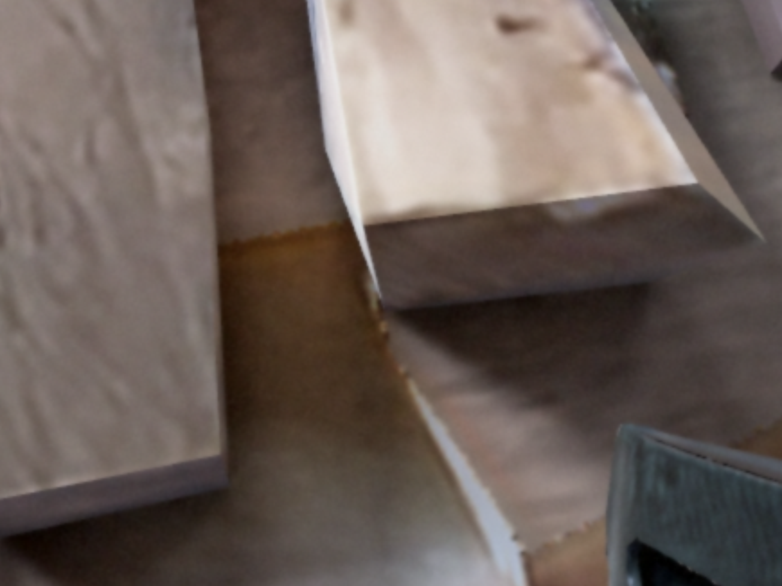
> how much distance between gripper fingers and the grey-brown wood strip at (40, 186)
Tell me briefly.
roughly 9.6 cm
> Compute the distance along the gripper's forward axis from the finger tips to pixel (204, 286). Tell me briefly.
7.5 cm forward.
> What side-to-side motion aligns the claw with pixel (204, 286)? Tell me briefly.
For pixel (204, 286): 0.8 cm to the left.
